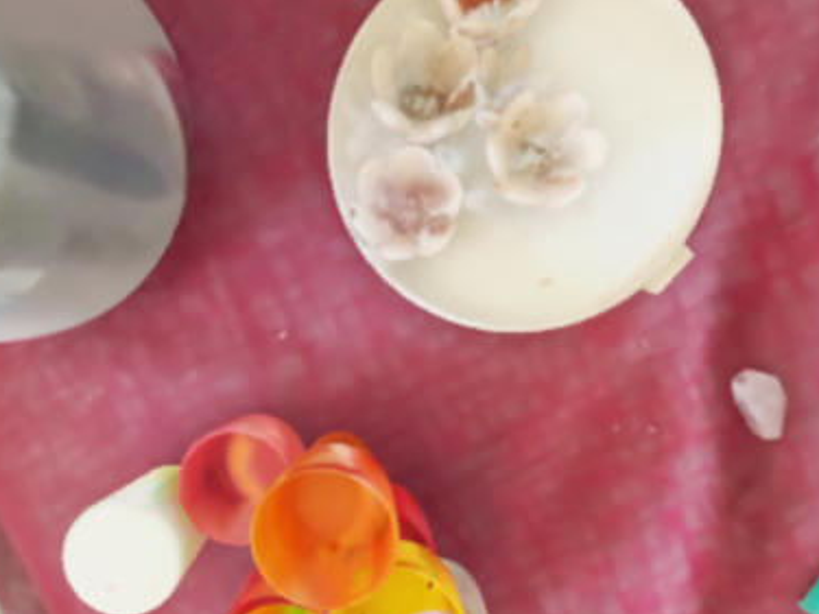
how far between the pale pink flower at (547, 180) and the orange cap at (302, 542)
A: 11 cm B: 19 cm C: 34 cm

A

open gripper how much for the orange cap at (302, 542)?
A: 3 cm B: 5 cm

A

